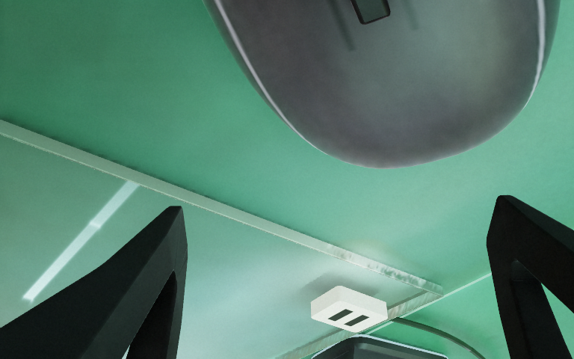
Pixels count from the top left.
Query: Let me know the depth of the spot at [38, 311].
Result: 0.085m
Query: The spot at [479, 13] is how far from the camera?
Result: 0.109m
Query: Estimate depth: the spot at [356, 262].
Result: 0.243m
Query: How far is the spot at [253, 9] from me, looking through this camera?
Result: 0.112m
